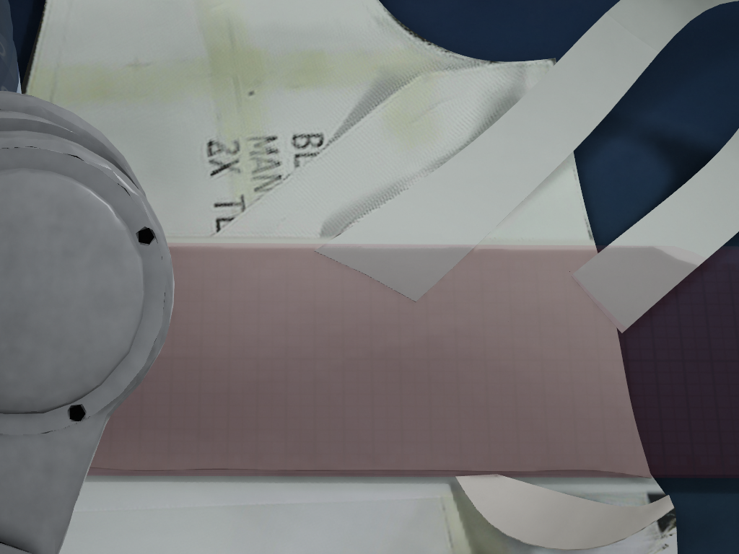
Need to know how much deeper the surface at (247, 24) is than the surface at (33, 504). Reply in plain English.
Estimated 48.7 cm.
Can you tell how far the surface at (452, 207) is from the camera? Reply in plain English.
The depth is 101.2 cm.
Range to the surface at (247, 122)? Reply in plain English.
The camera is 103.7 cm from the surface at (247, 122).
What depth would a depth sensor at the camera report for the surface at (88, 8)? Reply in plain English.
I'd say 107.1 cm.
The surface at (366, 81) — depth? Reply in plain English.
Estimated at 105.1 cm.
Depth reading at the surface at (232, 491)? Reply in plain English.
Estimated at 93.8 cm.
